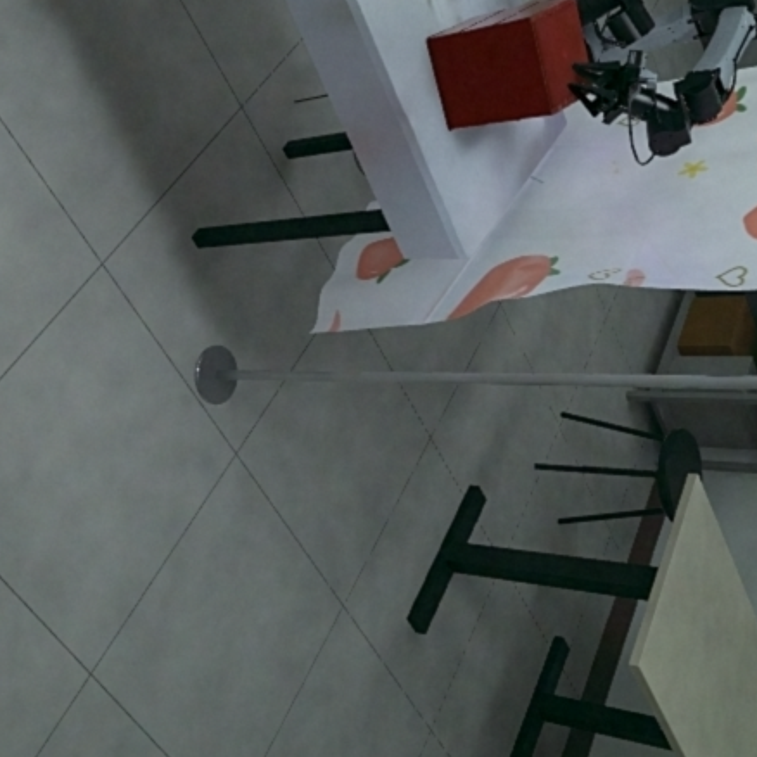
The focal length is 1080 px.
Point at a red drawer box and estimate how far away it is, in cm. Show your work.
Pixel: (524, 83)
Edge pixels: (435, 83), (585, 46)
Size in pixels = √((585 - 435)² + (83 - 46)²) = 154 px
True size ≈ 28.4 cm
Distance = focal length × true size / size in pixels = 1080 × 28.4 / 154 = 199.2 cm
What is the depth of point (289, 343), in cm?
277.0
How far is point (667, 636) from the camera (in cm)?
273.1
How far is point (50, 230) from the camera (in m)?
2.21
